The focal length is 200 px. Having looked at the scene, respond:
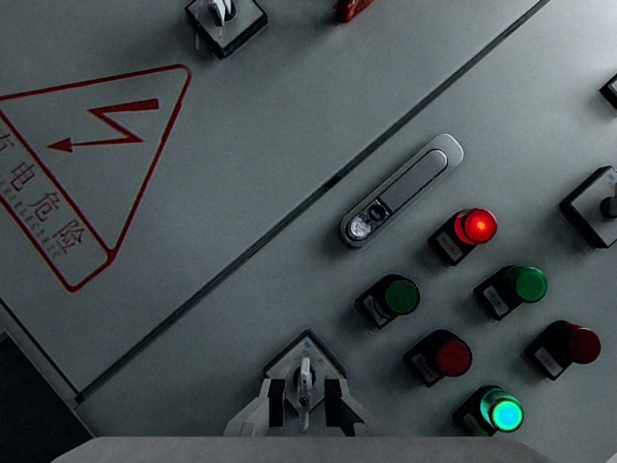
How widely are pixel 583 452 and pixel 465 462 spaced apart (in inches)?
8.20

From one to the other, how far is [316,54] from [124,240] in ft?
0.738

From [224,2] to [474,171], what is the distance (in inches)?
9.43

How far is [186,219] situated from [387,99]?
0.647ft

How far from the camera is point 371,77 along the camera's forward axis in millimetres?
168

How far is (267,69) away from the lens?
0.168 meters

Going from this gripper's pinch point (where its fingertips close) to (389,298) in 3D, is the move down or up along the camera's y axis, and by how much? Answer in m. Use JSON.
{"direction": "up", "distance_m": 0.056}

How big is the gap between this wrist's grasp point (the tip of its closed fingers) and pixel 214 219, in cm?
14.2

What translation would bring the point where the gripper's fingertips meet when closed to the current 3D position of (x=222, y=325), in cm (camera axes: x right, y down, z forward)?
(-6.8, -2.9, 2.7)

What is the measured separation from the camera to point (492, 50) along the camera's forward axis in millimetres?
170

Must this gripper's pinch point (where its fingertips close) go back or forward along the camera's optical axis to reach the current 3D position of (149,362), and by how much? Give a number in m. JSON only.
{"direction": "forward", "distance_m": 0.026}

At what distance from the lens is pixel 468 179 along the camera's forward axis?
16.7 centimetres

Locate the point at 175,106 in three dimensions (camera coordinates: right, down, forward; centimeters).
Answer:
(-11.2, -10.5, 16.7)

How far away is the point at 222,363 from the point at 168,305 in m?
0.065

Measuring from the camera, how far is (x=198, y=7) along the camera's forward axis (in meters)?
0.162

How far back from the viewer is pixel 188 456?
77 mm

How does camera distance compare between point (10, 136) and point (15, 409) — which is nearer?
point (10, 136)

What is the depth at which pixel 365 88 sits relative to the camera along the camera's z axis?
168 mm

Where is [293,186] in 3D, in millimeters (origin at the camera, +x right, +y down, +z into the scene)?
(-12, -37, 166)

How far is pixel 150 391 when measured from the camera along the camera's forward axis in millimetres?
161

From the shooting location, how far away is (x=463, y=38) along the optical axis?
0.557ft

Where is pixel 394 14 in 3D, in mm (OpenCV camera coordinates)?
(73, -186, 170)

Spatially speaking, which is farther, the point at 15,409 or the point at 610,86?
the point at 15,409

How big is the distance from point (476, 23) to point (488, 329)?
0.260 m
